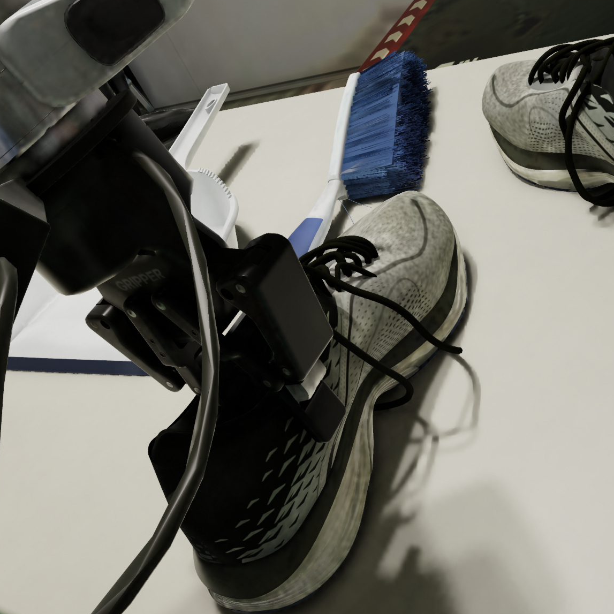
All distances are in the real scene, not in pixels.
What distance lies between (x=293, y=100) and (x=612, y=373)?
22.22 inches

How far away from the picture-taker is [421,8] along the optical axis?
77.62 inches

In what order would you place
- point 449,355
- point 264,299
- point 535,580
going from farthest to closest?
point 449,355 > point 535,580 > point 264,299

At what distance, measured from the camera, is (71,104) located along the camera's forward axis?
28.0cm

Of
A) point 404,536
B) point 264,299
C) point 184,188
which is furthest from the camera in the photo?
point 404,536

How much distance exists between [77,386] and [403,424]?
0.301 meters

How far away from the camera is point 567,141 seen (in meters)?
0.478

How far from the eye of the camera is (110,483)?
1.721ft

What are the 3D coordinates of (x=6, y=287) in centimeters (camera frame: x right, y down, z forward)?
(-7.4, -0.5, 19.4)

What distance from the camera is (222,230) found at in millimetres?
627

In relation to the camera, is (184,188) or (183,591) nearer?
(184,188)

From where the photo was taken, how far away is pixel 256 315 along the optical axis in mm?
306

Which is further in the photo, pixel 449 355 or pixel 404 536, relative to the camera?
pixel 449 355

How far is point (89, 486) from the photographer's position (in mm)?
532

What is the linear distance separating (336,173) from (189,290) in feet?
1.119

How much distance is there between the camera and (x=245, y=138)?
0.859 meters

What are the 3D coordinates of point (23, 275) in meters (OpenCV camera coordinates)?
(-0.080, -0.009, 0.220)

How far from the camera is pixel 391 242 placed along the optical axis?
479mm

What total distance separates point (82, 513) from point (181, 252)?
0.276 meters

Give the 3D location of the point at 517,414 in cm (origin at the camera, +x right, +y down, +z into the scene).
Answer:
(11.2, 5.7, 42.2)

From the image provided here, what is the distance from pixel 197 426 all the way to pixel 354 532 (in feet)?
0.733

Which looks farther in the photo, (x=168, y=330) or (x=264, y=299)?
(x=168, y=330)

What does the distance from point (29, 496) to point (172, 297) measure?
0.980 ft
